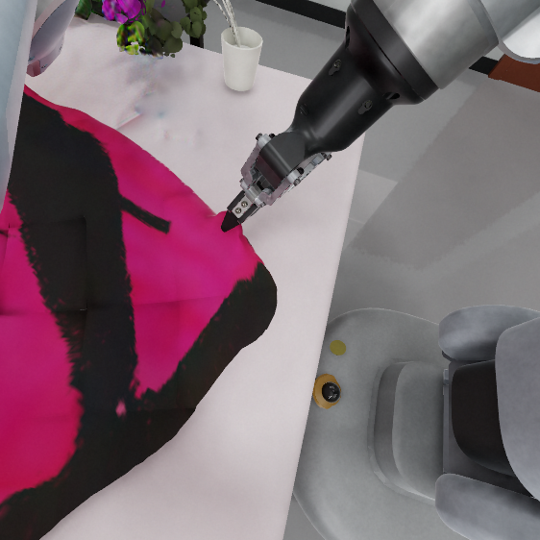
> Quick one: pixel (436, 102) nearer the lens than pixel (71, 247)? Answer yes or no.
No.
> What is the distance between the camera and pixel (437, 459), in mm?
Approximately 526 mm.
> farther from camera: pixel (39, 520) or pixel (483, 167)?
Pixel (483, 167).
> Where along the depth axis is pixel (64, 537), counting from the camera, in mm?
Approximately 270 mm.
